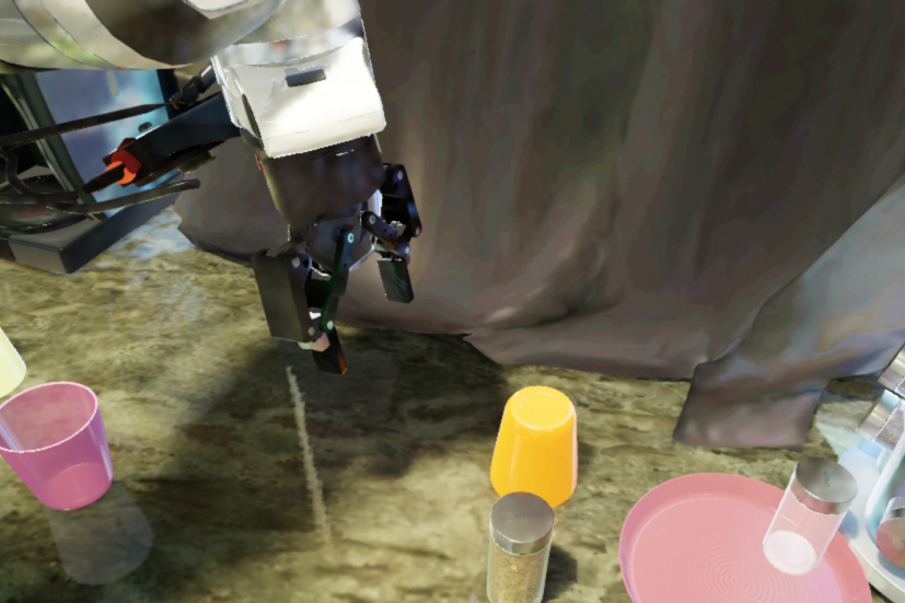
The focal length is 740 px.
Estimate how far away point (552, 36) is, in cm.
65.4
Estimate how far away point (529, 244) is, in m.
0.771
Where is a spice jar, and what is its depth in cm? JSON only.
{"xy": [895, 377], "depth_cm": 57.9}
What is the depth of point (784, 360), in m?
0.683
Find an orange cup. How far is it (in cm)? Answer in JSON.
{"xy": [522, 441], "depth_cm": 58.8}
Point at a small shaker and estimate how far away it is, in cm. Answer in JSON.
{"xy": [514, 586], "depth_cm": 52.2}
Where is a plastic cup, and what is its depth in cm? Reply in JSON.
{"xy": [51, 452], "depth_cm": 54.8}
